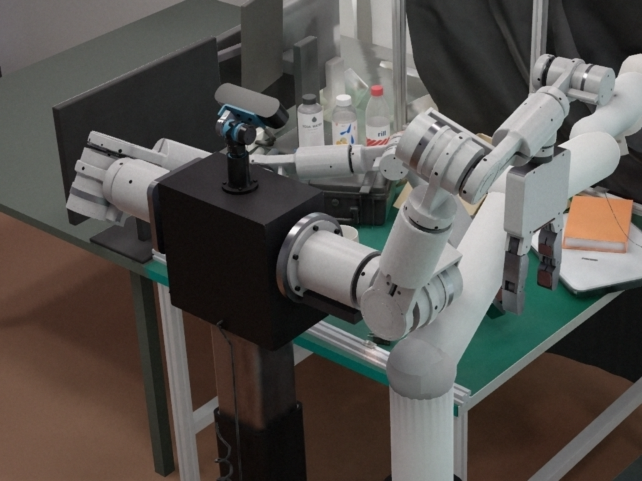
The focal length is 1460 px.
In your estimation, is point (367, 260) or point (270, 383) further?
point (270, 383)

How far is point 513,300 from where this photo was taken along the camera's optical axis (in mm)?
2673

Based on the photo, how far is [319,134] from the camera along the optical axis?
3.796 metres

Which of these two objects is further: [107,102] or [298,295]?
[107,102]

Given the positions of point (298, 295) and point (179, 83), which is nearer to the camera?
point (298, 295)

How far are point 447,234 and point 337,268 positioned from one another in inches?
12.11

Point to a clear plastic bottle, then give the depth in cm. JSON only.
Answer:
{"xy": [381, 121], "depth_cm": 373.4}

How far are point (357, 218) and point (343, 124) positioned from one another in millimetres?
245

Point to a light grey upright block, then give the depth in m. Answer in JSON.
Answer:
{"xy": [335, 71], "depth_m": 4.285}

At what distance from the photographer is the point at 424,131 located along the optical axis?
2299 millimetres

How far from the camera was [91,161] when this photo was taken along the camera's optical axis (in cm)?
303.1

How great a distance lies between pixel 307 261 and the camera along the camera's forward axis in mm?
2674

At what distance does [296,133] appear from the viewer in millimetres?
4279

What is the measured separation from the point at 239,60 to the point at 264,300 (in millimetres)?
1339

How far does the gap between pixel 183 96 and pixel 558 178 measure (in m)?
1.313

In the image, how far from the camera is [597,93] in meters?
2.448

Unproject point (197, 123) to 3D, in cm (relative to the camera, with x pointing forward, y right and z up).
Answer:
(374.3, -31.6, 30.2)

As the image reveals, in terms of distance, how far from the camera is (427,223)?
92.94 inches

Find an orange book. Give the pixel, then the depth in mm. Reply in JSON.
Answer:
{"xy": [591, 228], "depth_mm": 3645}

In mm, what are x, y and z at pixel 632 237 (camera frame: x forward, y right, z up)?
(3659, 782, 7)
